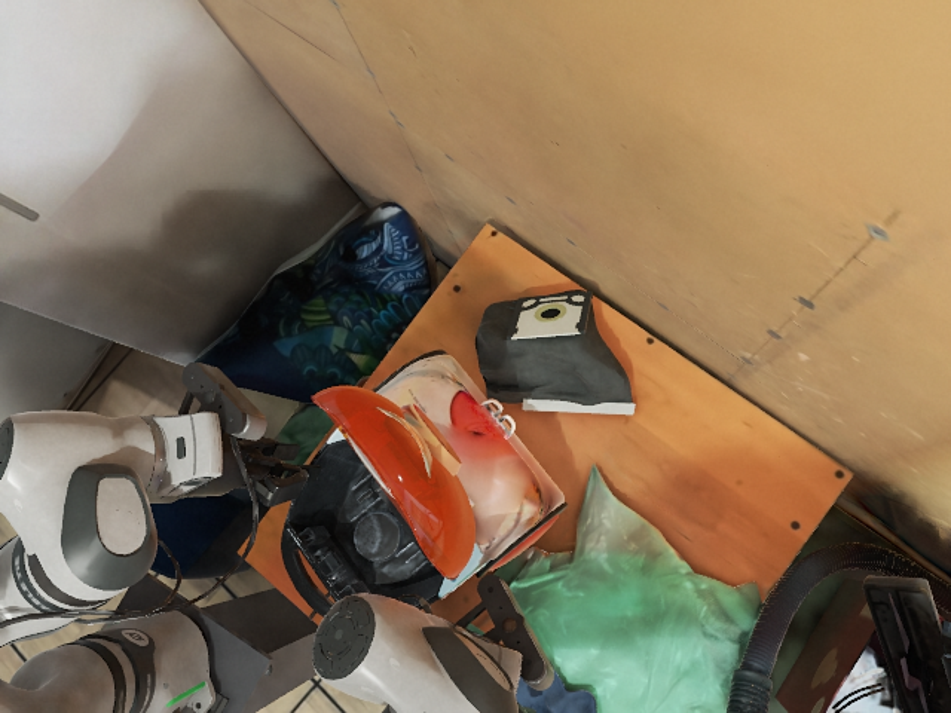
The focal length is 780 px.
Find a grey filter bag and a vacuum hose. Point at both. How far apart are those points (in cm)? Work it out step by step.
Grey filter bag: at (525, 367), depth ≈ 98.2 cm
Vacuum hose: at (766, 645), depth ≈ 89.5 cm
Difference across the image ≈ 41.7 cm
Depth difference = 98.2 - 89.5 = 8.7 cm
Distance = sqrt(difference across the image^2 + depth difference^2) = sqrt(41.7^2 + 8.7^2) = 42.6 cm
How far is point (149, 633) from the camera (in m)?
0.977
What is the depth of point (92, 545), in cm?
65.2
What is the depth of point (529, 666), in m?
0.750
